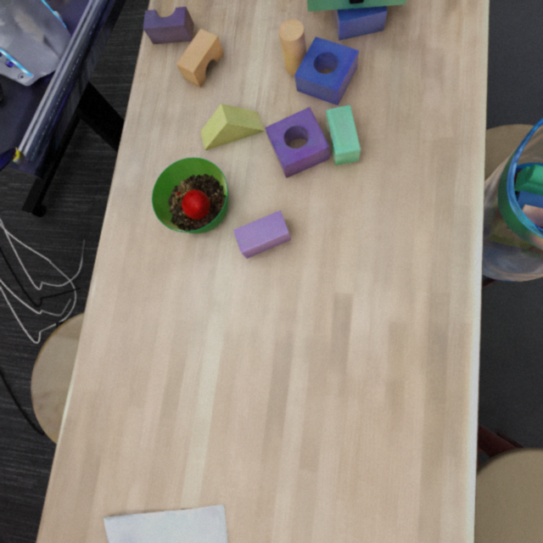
<question>So how far away from us is the small green block at (344, 152) in this picture?</question>
<answer>55.6cm.</answer>
<question>the depth at the red strawberry at (199, 200)?</question>
<answer>56.0cm.</answer>
<question>distance from camera to the small plain purple block at (275, 229)?</question>
<answer>55.0cm.</answer>
<question>Determine the distance from the small plain purple block at (275, 229) to the small green block at (344, 152).</question>
<answer>15.4cm.</answer>
<question>Find out if the blue block at (335, 59) is farther than 100cm from the camera</question>
<answer>No.</answer>
<question>the camera and the green bowl at (159, 206) less than 100cm apart?</question>
<answer>Yes.</answer>
<question>For the point at (33, 114) and the point at (146, 482), which is farther from the camera?</question>
<answer>The point at (33, 114).</answer>
<question>Compute the depth of the point at (177, 235) in camera coordinates.</question>
<answer>61.2cm.</answer>
